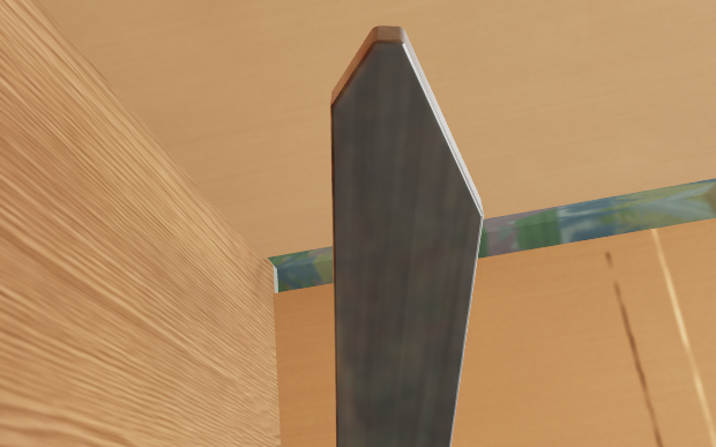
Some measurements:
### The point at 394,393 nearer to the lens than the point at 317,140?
Yes

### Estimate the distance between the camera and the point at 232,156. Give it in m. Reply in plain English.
I'd estimate 0.65 meters.

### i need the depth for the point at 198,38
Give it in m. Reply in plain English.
That's 0.52 meters.

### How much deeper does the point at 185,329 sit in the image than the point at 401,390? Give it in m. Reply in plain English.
by 0.53 meters

